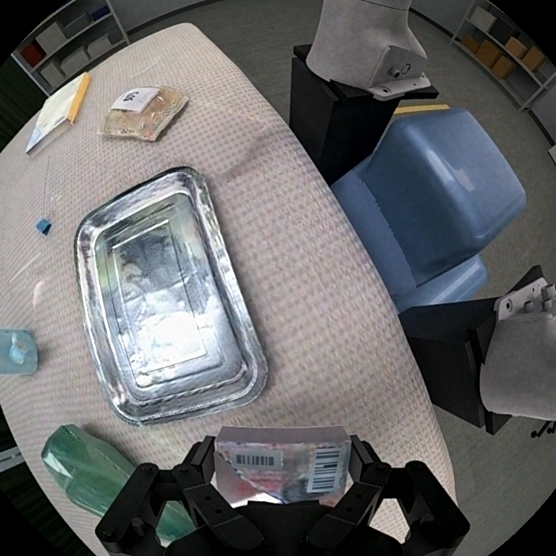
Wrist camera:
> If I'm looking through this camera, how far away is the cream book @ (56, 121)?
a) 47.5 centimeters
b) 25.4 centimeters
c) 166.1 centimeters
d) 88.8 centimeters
b) 25.4 centimeters
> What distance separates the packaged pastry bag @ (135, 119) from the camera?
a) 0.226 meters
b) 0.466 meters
a) 0.226 meters
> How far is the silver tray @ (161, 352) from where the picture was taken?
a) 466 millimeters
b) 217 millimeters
b) 217 millimeters
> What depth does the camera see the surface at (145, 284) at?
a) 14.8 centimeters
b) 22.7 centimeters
b) 22.7 centimeters
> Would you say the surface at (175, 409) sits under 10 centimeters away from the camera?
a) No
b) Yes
a) No
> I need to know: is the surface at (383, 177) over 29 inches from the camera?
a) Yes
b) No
b) No
